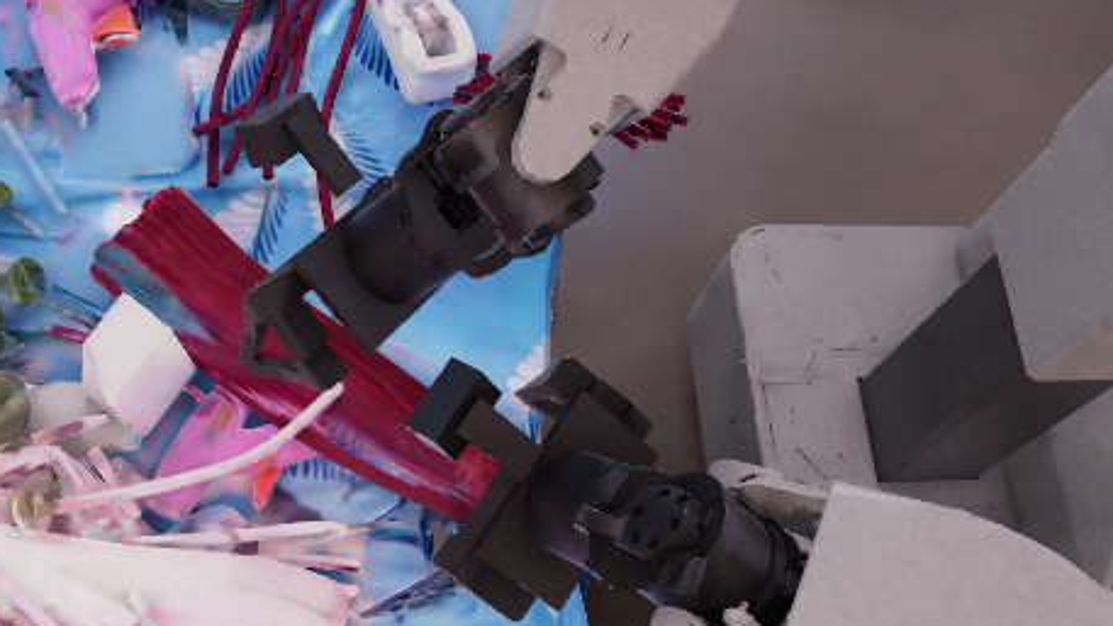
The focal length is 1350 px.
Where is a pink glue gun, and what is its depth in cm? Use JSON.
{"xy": [66, 59], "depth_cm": 89.6}
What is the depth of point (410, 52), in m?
0.93
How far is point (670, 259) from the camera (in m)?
1.79
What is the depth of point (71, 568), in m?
0.74
